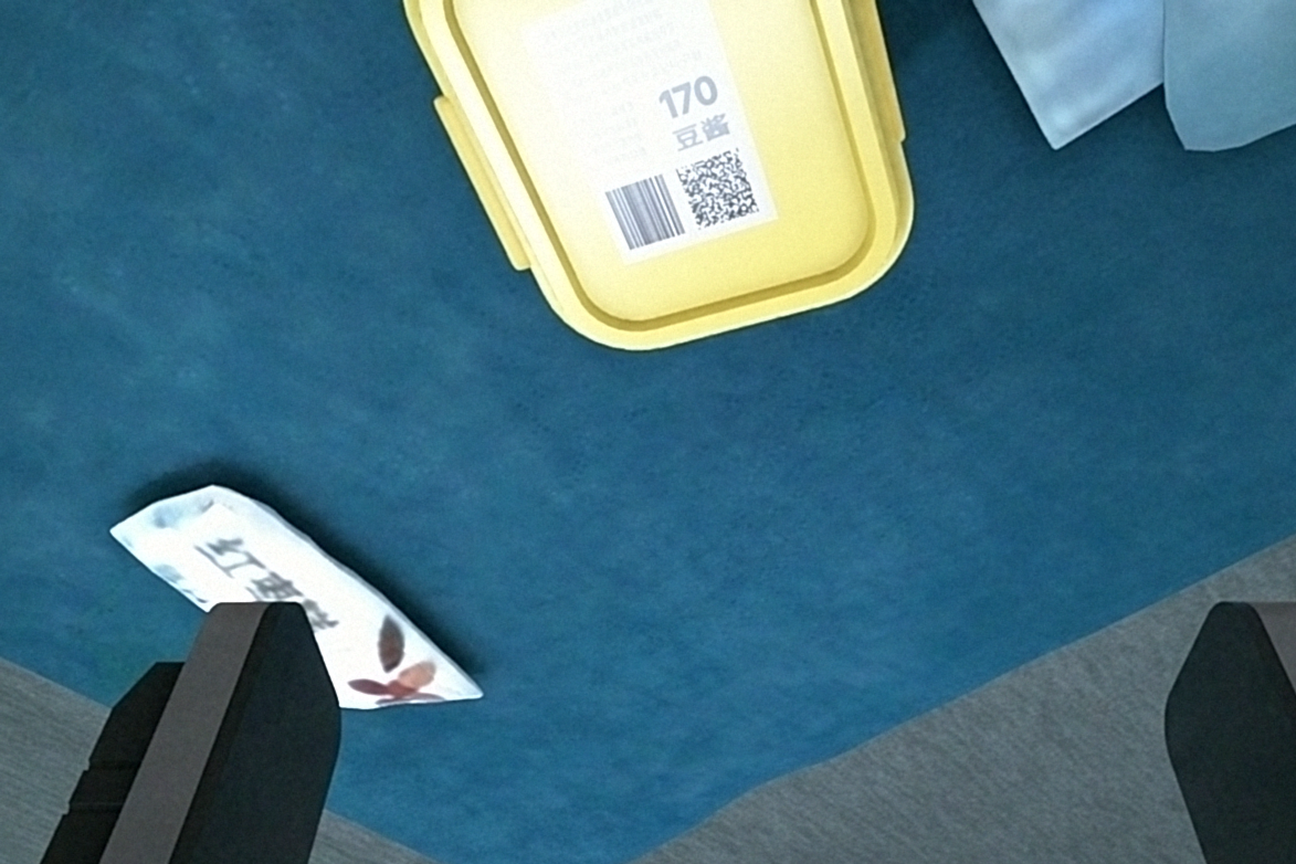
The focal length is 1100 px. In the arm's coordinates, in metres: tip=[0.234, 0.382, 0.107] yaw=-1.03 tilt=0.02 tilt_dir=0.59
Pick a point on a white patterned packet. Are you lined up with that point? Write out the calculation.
White patterned packet: at (204, 545)
Going straight down, the gripper lands at: (733, 116)
Gap right in the image ≈ -0.155 m
Gap up in the image ≈ -0.147 m
Image right, in the arm's axes = (cos(yaw), sin(yaw)) = (cos(-1.03), sin(-1.03)) = (0.515, -0.857)
Image up, in the arm's axes = (-sin(yaw), cos(yaw)) = (0.857, 0.515)
Move = gap right × image right + gap up × image up = -0.155 × (0.515, -0.857) + (-0.147) × (0.857, 0.515) = (-0.206, 0.057) m
Target = tip + move = (0.234, 0.382) + (-0.206, 0.057) = (0.028, 0.439) m
Length of the move = √((-0.206)² + 0.057²) = 0.214 m
Lined up (within 0.02 m)? 0.214 ≥ 0.02, so no
